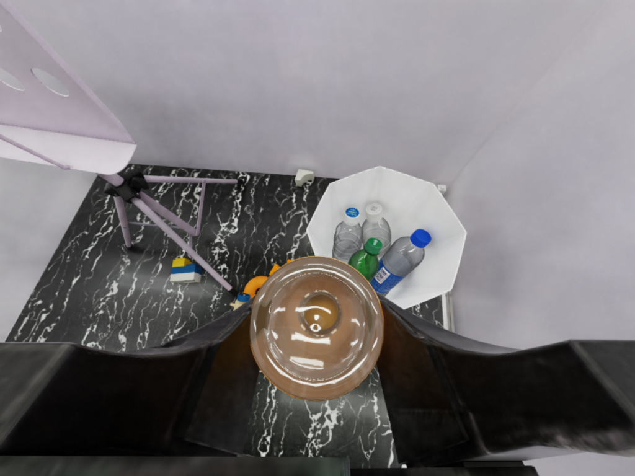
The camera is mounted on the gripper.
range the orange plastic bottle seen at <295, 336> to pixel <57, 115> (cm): 30.4
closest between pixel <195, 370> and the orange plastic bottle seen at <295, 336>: pixel <195, 370>
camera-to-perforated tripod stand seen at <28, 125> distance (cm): 23.6
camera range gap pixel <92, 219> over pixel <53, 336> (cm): 12.2
